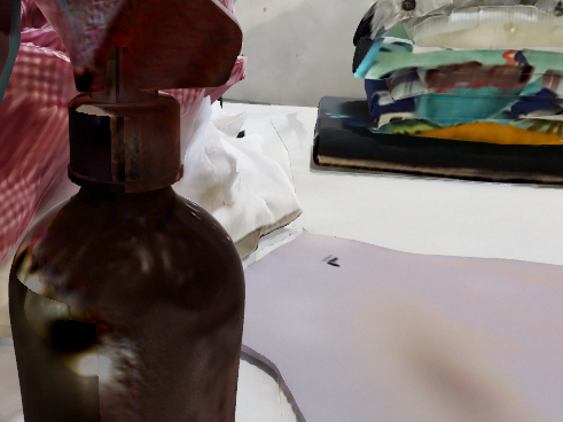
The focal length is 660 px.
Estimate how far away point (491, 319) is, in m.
0.399
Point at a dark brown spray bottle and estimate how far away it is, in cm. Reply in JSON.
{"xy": [149, 290], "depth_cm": 16.9}
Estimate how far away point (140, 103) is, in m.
0.169
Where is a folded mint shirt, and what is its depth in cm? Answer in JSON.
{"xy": [384, 64], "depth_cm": 64.9}
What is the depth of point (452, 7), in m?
0.617
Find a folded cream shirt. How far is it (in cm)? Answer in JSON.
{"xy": [497, 21], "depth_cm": 61.1}
